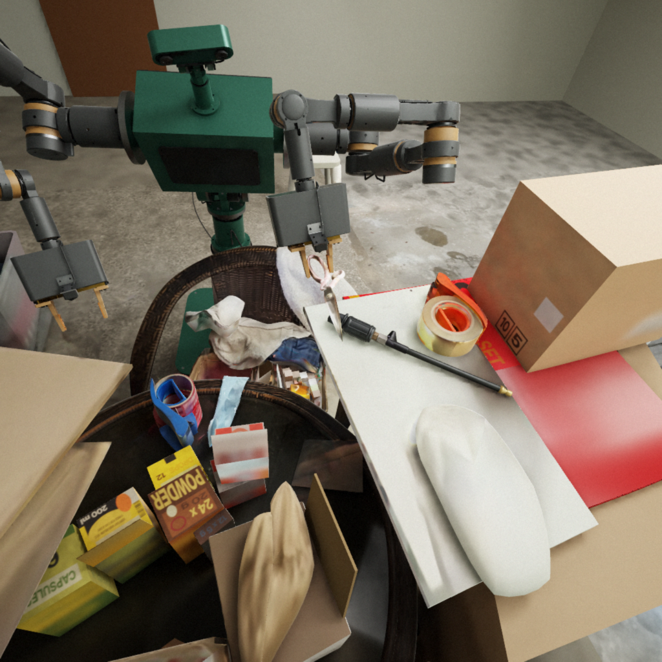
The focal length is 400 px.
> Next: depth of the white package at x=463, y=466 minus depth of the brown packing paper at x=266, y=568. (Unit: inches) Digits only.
4.2
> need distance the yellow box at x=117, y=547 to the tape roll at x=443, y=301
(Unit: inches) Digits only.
28.6
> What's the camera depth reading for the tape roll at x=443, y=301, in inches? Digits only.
33.3
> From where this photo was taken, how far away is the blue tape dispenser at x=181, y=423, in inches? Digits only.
32.3
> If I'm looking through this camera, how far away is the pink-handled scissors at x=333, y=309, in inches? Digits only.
28.2
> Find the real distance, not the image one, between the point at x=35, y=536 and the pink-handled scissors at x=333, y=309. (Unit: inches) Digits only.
20.8
